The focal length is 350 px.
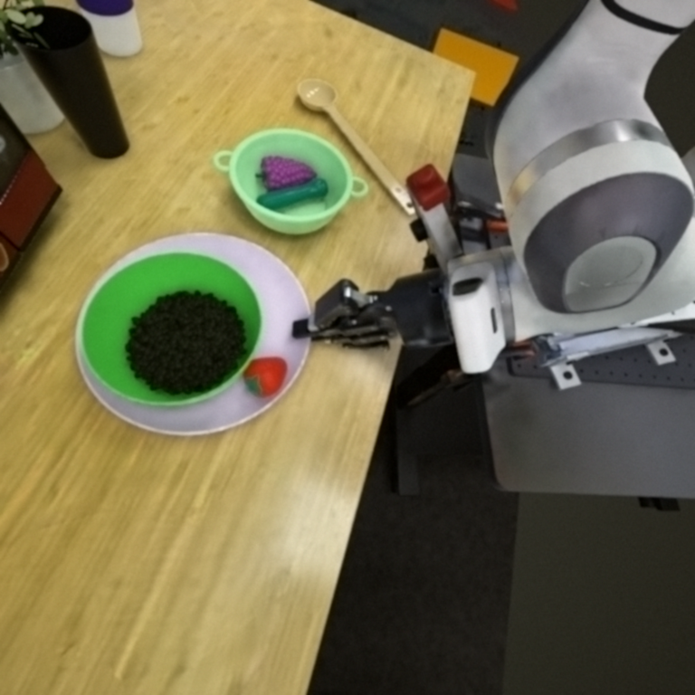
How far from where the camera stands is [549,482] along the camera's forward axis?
1.494ft

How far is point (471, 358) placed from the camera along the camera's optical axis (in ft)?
0.888

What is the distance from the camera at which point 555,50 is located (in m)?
0.236

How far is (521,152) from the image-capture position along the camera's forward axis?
0.235m

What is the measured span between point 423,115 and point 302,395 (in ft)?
1.840

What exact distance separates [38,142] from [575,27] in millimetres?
611

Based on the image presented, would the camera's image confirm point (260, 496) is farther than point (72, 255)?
No

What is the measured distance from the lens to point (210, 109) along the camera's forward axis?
0.543 metres

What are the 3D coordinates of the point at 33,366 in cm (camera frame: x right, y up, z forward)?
(-32.5, -1.9, 36.3)

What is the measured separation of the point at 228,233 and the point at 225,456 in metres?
0.286

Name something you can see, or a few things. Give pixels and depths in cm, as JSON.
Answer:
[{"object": "purple grapes", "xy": [279, 169], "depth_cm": 46.9}, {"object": "beige spoon", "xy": [318, 98], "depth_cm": 59.3}, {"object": "black cup", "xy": [88, 115], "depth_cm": 41.4}, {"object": "light green container", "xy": [318, 217], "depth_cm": 42.9}]

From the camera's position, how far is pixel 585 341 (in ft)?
1.574

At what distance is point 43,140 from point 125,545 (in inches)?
20.55

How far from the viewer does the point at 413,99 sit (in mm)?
644

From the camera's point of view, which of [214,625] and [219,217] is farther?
[219,217]

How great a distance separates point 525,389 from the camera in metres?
0.501

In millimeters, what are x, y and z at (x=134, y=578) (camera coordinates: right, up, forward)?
(-190, -207, 312)

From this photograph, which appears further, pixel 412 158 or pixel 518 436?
pixel 412 158
